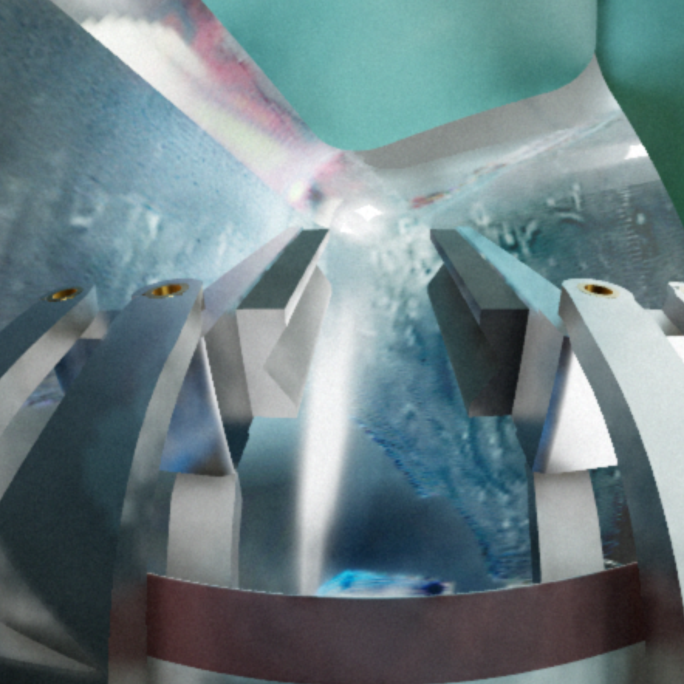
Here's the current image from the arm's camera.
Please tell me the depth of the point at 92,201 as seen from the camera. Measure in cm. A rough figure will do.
10 centimetres
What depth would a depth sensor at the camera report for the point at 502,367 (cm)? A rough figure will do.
6 centimetres
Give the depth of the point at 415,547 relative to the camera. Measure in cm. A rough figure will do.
21 centimetres
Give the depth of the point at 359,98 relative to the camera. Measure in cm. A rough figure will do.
15 centimetres
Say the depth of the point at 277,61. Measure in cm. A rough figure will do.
12 centimetres
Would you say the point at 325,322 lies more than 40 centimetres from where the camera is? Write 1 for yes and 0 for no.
0
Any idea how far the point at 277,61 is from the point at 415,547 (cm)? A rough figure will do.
24 centimetres
